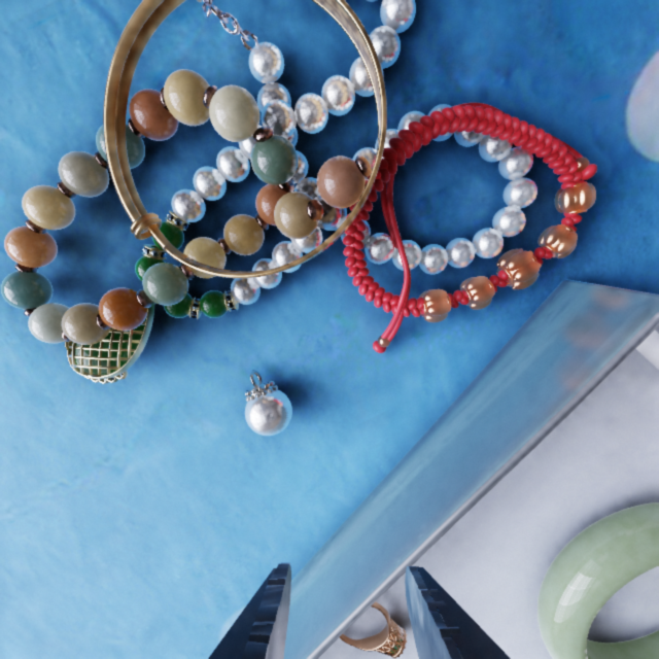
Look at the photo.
Q: Verify: the pearl earring near [271, 414] has smaller depth from the camera than the gold bangle near [112, 135]. Format: JSON
A: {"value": false}
Q: depth from camera for the white pearl necklace near [273, 108]
I need it in cm. A rough figure will do. Format: JSON
A: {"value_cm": 8}
Q: is the red cord bracelet near [562, 162] behind the multicolour bead bracelet near [241, 114] depth-wise
Format: JSON
A: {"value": true}
Q: How far is the spot at pixel [579, 546] from the white pearl necklace near [273, 108] (cm)? A rough figure will do. Format: JSON
A: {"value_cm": 16}
Q: Looking at this photo, what's the depth of the gold ring near [388, 637] (cm)? A rough figure will do. Format: JSON
A: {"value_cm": 13}
